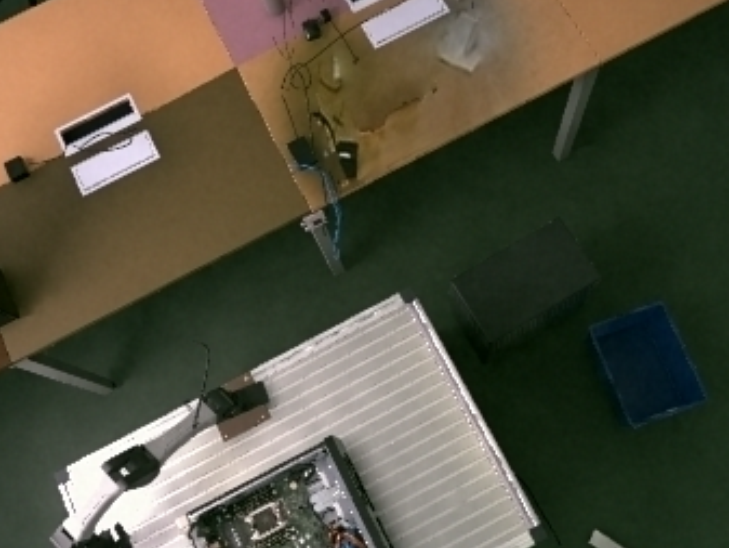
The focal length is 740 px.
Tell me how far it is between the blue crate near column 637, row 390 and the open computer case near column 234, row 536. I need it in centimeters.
about 166 cm
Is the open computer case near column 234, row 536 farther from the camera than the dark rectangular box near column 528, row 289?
no
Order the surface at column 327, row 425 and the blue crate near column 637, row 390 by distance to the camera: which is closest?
the surface at column 327, row 425
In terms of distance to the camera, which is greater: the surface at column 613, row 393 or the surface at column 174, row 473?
the surface at column 613, row 393
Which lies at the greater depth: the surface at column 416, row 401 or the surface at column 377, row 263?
the surface at column 377, row 263
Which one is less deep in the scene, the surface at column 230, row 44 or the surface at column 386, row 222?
the surface at column 230, row 44
